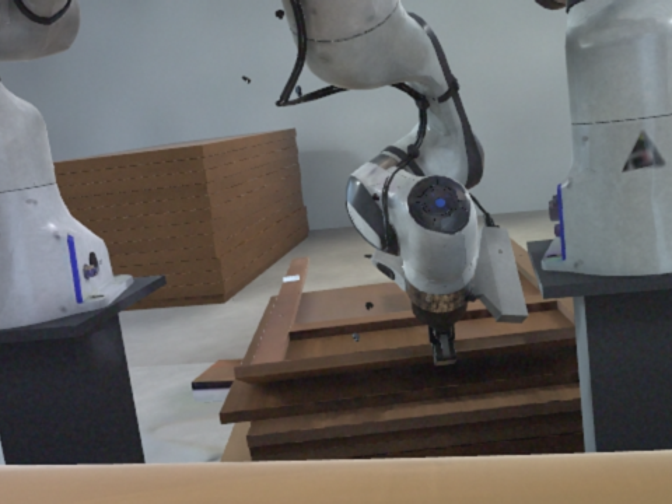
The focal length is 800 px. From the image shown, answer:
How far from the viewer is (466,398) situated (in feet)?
3.721

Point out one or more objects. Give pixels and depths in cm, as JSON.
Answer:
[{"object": "brown wooden plank", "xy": [277, 318], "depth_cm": 158.3}, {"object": "wide brown board", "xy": [300, 364], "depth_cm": 114.7}]

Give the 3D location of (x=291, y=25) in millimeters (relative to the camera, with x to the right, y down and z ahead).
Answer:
(-42, -215, 762)

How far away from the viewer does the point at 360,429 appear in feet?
3.606

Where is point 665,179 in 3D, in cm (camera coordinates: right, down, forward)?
(29.7, -6.5, 71.4)

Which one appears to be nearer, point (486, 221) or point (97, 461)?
point (97, 461)

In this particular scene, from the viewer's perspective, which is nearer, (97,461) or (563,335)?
(97,461)

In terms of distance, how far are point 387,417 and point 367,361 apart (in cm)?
8.6

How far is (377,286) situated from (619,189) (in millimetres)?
1131

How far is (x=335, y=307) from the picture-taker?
1.689m

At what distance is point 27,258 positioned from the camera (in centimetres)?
84.9

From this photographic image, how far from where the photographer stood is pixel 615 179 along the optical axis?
724 millimetres

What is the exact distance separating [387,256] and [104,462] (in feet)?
1.356

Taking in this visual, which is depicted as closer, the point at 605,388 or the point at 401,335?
the point at 605,388

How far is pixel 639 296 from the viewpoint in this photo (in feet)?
2.542

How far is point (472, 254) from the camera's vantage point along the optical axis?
90.2 centimetres

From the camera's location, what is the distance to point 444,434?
1106 mm

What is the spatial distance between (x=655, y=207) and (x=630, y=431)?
0.238 metres
